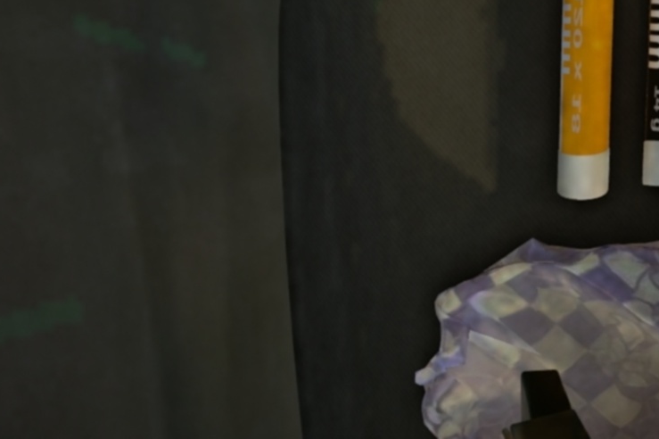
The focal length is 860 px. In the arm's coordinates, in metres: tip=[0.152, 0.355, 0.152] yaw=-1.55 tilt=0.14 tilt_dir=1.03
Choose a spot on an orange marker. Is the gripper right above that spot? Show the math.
Orange marker: pixel (586, 95)
Spot straight below the gripper: (588, 268)
Gap right in the image: about 0.001 m
Gap up in the image: about 0.059 m
Image right, in the arm's axes = (cos(yaw), sin(yaw)) = (cos(-1.55), sin(-1.55)) = (0.021, -1.000)
Image up, in the arm's axes = (-sin(yaw), cos(yaw)) = (1.000, 0.021)
Move = gap right * image right + gap up * image up = 0.001 * (0.021, -1.000) + 0.059 * (1.000, 0.021) = (0.059, 0.000) m
Goal = tip + move = (0.152, 0.355) + (0.059, 0.000) = (0.211, 0.355) m
Length of the move = sqrt(0.059^2 + 0.000^2) = 0.059 m
Lined up (within 0.02 m)? 0.059 >= 0.02, so no
